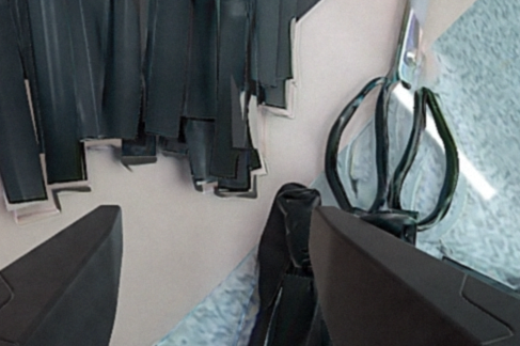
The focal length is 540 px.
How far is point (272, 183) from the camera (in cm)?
34.6
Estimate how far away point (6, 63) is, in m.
0.30
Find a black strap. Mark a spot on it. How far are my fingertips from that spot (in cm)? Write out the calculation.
Where the fingertips would meet: pixel (216, 231), depth: about 10.8 cm
Black strap: pixel (123, 125), depth: about 31.0 cm
Forward = object depth - fingertip depth = 31.0 - 10.8 = 20.2 cm
Right of the fingertips: about -4.2 cm
Down from the fingertips: about -2.5 cm
Total distance = sqrt(forward^2 + right^2 + down^2) = sqrt(20.2^2 + (-4.2)^2 + (-2.5)^2) = 20.8 cm
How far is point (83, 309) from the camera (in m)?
0.08
